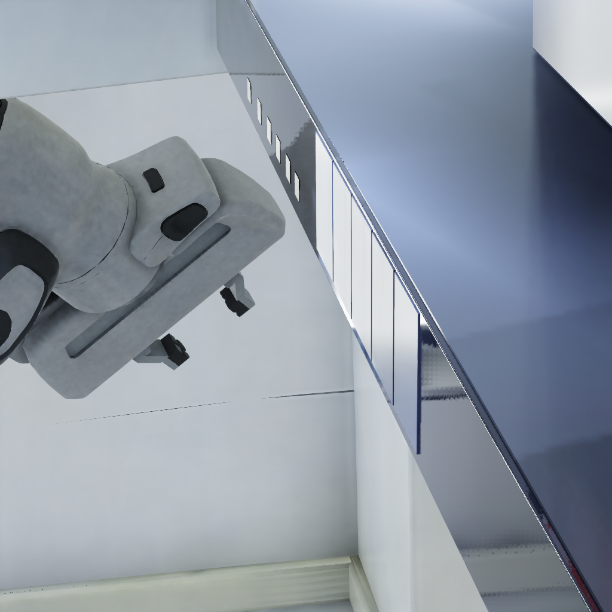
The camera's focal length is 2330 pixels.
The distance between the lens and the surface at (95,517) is 2.3 metres.
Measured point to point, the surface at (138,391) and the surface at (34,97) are 0.3 metres apart.
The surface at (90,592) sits 2.3 metres from the camera.
